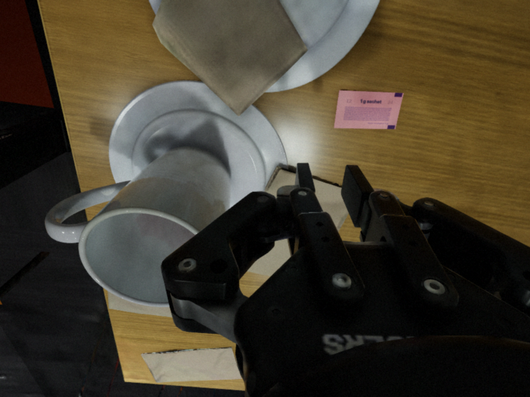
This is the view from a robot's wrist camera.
Q1. Looking at the image, how far left or right of the fingertips is the pink packet @ (371, 111)?
A1. Right: 5.9 cm.

Q2. How far should the hand move laterally to line up with the brown napkin @ (230, 53)?
A2. Left: 7.0 cm.

Q3. Does the end effector need a leftward or rightward shift to align with the spot at pixel (525, 59)?
A3. Right.

Q4. What left-right shift would put the TCP in line with the spot at pixel (220, 23)?
A4. Left: 7.6 cm.

Q5. Suppose you drive the end effector forward by 5.8 cm. Would you still come up short of the pink packet @ (371, 111)? (yes/no)
A5. Yes.

Q6. Give me the depth of the brown napkin @ (230, 53).
A6. 22.1 cm.

